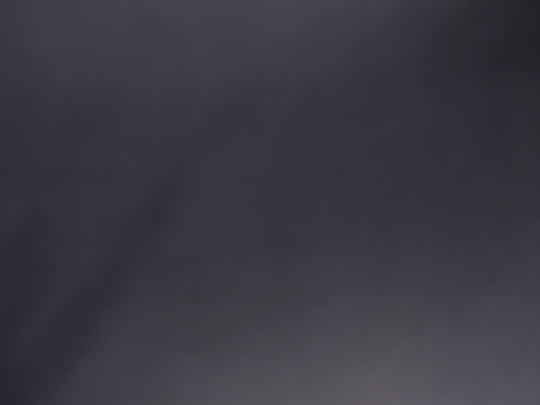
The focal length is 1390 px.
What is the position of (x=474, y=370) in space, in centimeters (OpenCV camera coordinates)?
(2.9, 2.3, 19.5)

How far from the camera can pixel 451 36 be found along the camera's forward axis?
177 mm

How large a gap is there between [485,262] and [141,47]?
55 millimetres

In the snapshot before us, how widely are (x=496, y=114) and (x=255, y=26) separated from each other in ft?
0.110

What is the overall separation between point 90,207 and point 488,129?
0.053 metres

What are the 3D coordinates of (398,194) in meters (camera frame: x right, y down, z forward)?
(0.017, -0.001, 0.185)

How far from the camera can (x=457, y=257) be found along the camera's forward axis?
0.188 meters

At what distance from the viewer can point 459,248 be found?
188mm

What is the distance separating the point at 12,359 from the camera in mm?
191

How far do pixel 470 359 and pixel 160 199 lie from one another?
49mm

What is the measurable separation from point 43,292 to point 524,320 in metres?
0.066

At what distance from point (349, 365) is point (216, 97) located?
0.043 metres

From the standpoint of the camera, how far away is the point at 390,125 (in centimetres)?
18.1

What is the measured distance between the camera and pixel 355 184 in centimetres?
18.4

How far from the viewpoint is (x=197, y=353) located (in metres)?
0.192

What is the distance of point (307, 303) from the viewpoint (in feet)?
0.623

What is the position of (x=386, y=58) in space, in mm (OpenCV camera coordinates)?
(15, -18, 178)

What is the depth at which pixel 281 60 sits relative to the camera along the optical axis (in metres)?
0.177
